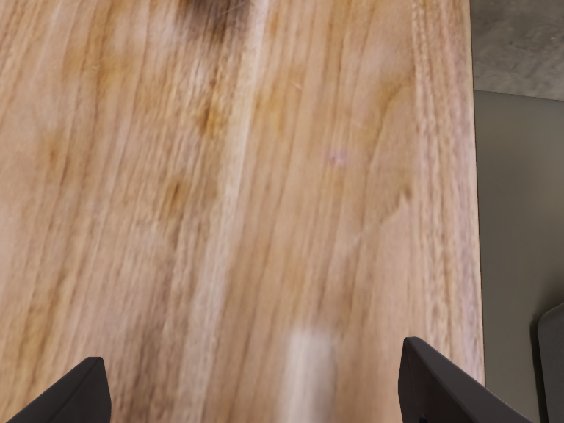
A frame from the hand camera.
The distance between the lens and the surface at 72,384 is 9.6 centimetres.
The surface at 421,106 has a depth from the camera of 28.3 centimetres.
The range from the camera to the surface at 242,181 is 26.1 centimetres.
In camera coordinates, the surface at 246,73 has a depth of 28.7 centimetres.
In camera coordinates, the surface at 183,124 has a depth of 27.3 centimetres.
